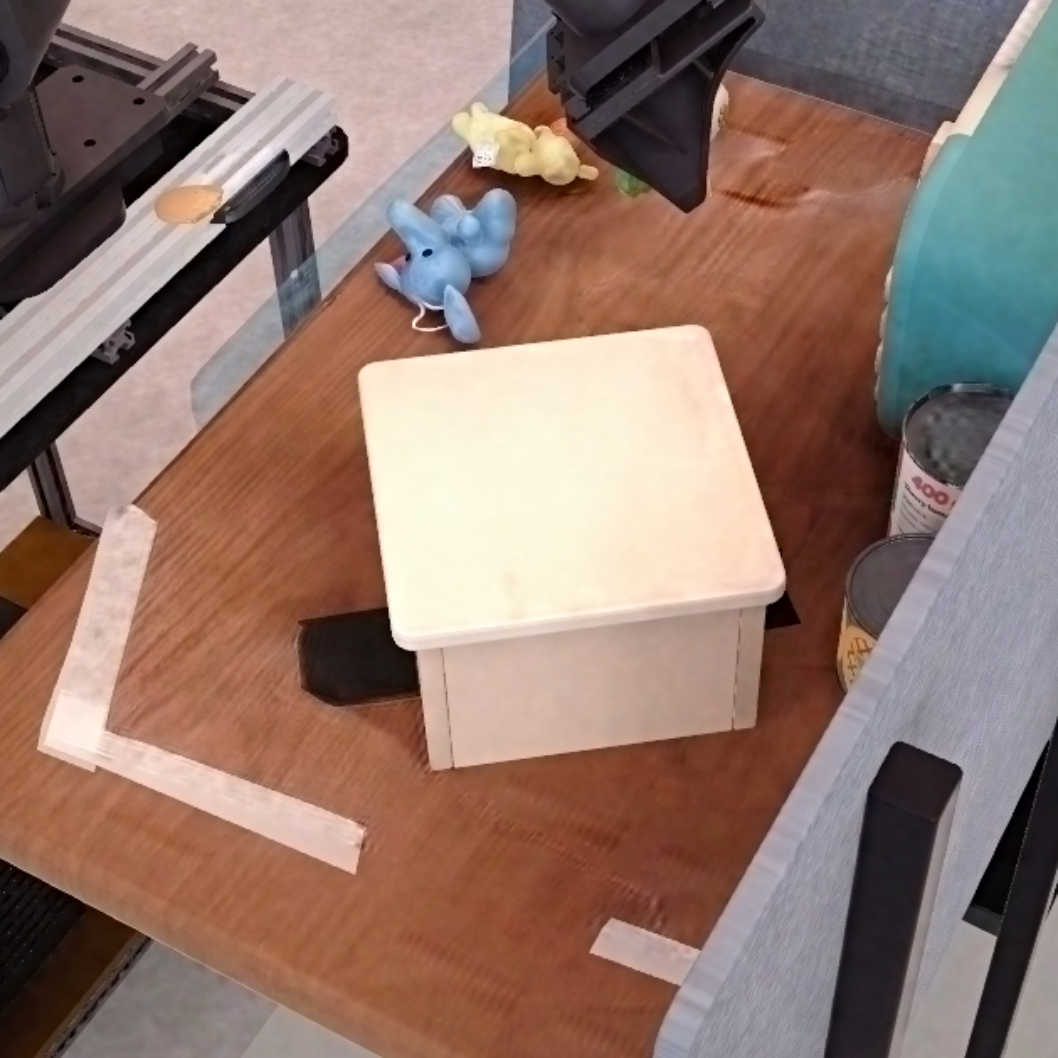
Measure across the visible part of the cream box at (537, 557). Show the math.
Physical span: about 16.8 cm
Opposite edges: (509, 346), (563, 753)
Apparent span = sqrt((563 - 509)^2 + (753 - 346)^2) = 411 px
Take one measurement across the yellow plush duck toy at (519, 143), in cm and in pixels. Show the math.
Physical span: about 6.8 cm
Opposite edges: (455, 132), (576, 154)
Apparent span = sqrt((576 - 455)^2 + (154 - 132)^2) = 123 px
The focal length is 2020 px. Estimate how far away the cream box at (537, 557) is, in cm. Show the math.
Distance from the camera = focal length * physical span / apparent span = 2020 * 16.8 / 411 = 82.6 cm
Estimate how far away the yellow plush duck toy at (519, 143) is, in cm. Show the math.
Distance from the camera = focal length * physical span / apparent span = 2020 * 6.8 / 123 = 111.7 cm
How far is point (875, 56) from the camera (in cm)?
113.7
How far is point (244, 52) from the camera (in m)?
2.253
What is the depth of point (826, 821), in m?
0.501
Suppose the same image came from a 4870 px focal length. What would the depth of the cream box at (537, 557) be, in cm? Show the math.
Distance from the camera = focal length * physical span / apparent span = 4870 * 16.8 / 411 = 199.1 cm
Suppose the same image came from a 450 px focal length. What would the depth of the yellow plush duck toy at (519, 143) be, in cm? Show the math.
Distance from the camera = focal length * physical span / apparent span = 450 * 6.8 / 123 = 24.9 cm
